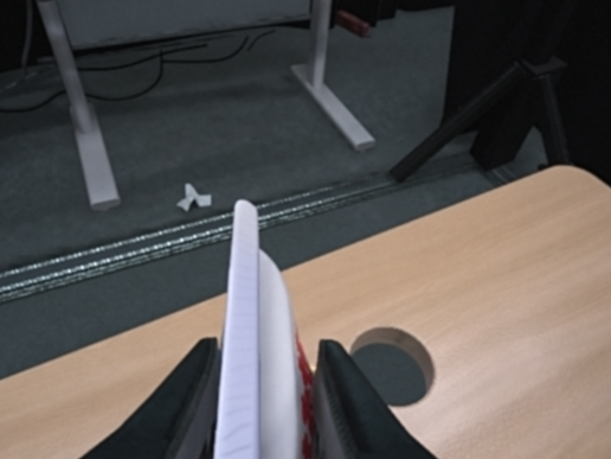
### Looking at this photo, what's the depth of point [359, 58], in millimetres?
1886

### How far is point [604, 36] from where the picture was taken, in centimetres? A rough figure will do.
131

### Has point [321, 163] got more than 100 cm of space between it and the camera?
Yep.

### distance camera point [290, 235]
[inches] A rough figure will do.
48

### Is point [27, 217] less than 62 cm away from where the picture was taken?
Nope.

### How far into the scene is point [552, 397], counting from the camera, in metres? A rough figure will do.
0.28

